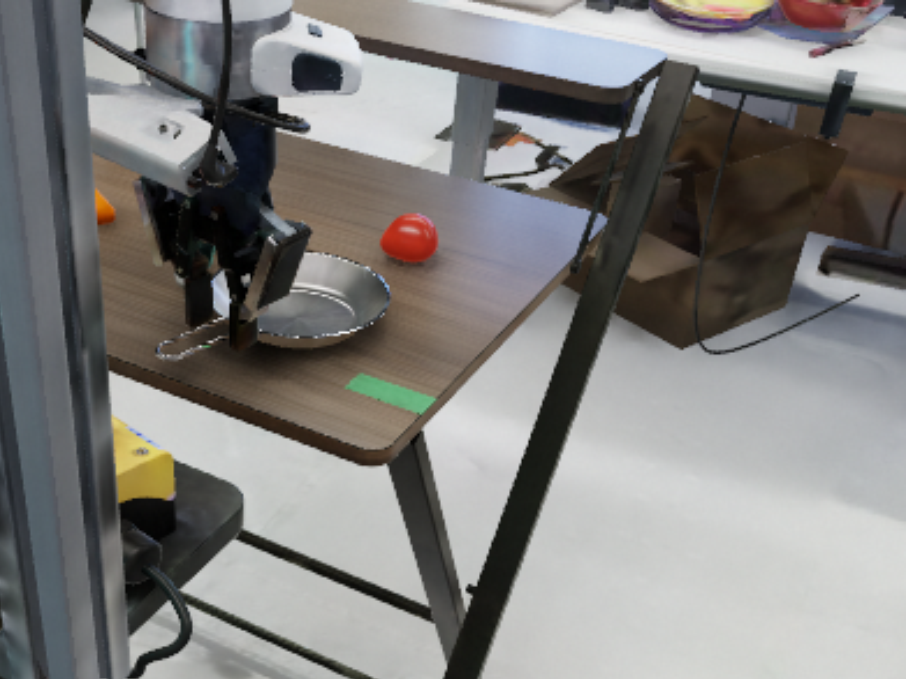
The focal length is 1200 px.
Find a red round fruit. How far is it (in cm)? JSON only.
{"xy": [422, 239], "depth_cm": 97.7}
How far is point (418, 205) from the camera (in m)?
1.100
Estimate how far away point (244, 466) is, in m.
1.954
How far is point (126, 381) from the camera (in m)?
2.152
